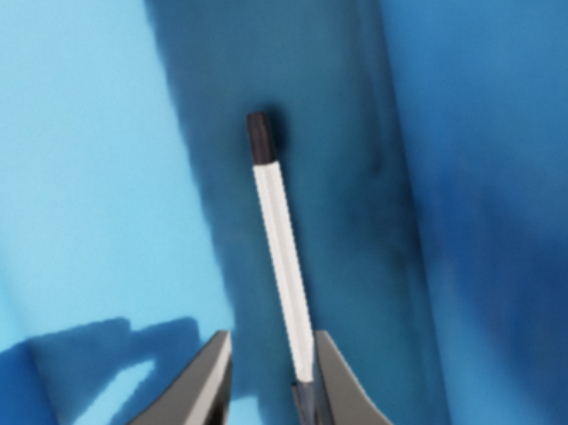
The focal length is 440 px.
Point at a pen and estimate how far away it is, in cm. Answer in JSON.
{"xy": [286, 244], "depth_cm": 14.1}
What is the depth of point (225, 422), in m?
0.101
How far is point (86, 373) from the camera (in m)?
0.152
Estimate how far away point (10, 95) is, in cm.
13.3
